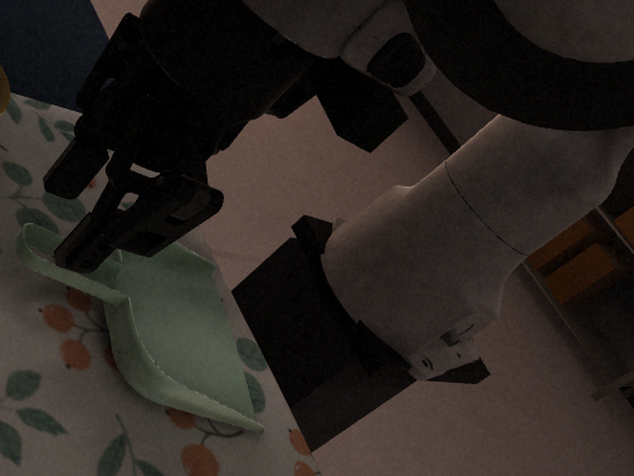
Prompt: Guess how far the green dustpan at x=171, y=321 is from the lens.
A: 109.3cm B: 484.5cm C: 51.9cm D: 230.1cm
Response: C

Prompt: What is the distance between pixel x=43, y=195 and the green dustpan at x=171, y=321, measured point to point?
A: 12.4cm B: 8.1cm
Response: A

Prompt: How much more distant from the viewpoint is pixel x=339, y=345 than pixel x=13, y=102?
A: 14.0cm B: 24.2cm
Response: A

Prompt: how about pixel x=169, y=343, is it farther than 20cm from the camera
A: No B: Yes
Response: B

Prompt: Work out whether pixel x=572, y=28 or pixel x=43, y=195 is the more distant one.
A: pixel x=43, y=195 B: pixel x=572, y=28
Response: A

